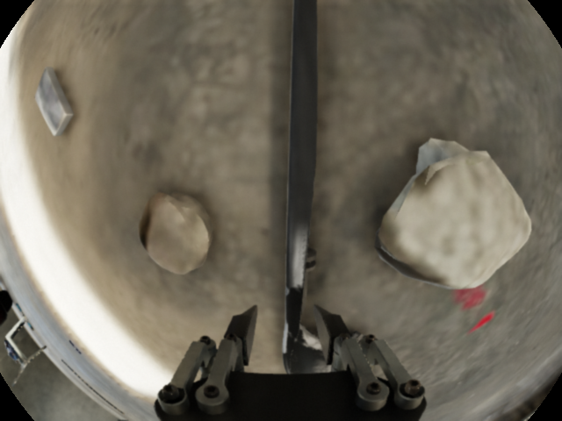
Pixel column 309, row 338 appears at a camera distance of 0.182 metres.
In gripper coordinates, the vertical delta from the gripper's pointing axis to pixel column 309, row 338 is 0.041 metres down.
To aim the arm at pixel column 152, row 256, jog it 0.116 metres to the left and 0.036 metres up.
